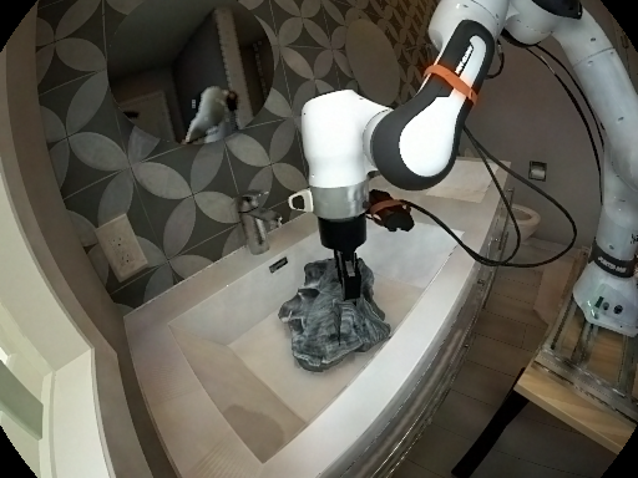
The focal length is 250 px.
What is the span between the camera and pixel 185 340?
388 mm

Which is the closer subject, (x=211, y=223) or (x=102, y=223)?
(x=102, y=223)

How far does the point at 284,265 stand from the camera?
1.919 ft

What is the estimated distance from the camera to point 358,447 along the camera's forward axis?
0.684 ft

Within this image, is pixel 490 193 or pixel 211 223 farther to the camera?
pixel 490 193

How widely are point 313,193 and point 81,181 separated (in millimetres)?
451

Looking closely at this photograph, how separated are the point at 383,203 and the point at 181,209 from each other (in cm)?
41.9

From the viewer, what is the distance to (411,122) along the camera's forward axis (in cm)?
22.3

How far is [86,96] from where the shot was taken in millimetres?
287

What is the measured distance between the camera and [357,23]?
72.7 centimetres

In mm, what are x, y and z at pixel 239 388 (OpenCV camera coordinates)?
(-122, 232, 334)

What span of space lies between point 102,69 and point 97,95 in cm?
5.8

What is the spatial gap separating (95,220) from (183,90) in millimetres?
326

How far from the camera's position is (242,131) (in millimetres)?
562

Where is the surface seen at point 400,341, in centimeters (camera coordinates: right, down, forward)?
(10.5, 13.2, 29.8)

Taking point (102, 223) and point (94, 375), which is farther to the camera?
point (102, 223)

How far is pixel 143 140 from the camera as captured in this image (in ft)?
1.33
